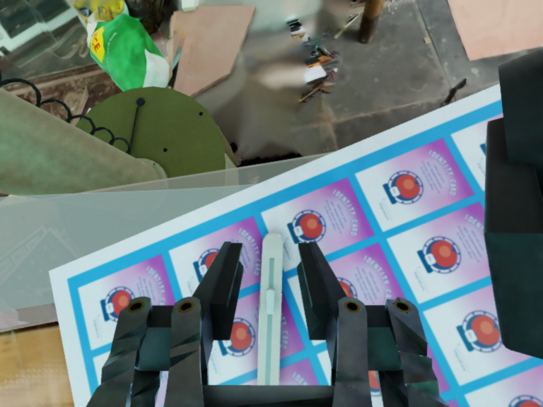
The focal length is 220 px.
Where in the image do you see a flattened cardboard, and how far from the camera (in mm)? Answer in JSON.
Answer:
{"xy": [201, 32], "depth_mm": 1138}

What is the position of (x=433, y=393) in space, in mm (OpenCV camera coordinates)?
(44, 52, 60)

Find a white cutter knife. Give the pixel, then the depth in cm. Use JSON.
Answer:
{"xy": [269, 276], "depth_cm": 16.5}

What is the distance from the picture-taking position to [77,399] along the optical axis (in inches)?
6.80

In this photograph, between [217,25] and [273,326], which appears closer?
[273,326]

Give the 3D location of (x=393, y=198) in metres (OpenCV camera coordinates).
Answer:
(0.099, -0.004, 0.177)

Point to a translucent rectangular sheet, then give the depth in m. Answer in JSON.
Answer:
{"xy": [108, 220], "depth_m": 0.197}

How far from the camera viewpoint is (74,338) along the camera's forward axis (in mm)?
181

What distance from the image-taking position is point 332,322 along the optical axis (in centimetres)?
9.0

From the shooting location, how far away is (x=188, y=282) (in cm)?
18.0

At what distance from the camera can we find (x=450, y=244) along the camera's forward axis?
16.8 cm

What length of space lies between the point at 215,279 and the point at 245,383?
0.11 m

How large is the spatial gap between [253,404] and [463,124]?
0.24 metres

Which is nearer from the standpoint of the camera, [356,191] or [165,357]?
[165,357]

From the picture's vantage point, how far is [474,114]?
7.13 inches

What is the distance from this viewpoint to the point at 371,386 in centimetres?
15.7

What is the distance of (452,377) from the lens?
15.4cm

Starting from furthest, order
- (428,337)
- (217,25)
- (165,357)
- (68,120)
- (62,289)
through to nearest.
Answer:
(217,25) > (68,120) > (62,289) > (428,337) > (165,357)

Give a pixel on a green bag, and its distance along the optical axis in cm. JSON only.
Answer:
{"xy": [123, 63], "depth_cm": 93.1}

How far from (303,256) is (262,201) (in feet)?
0.23

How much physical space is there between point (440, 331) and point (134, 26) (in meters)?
1.31
